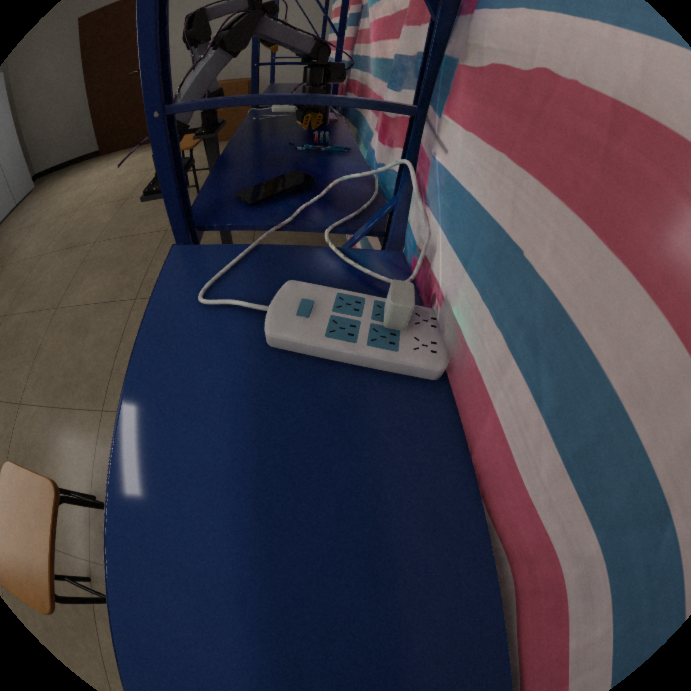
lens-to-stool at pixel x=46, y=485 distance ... 39.1 centimetres.
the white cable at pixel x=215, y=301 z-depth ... 37.1 centimetres.
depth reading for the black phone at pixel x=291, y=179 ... 57.2 centimetres.
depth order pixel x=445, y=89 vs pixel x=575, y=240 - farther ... Pixel x=445, y=89.
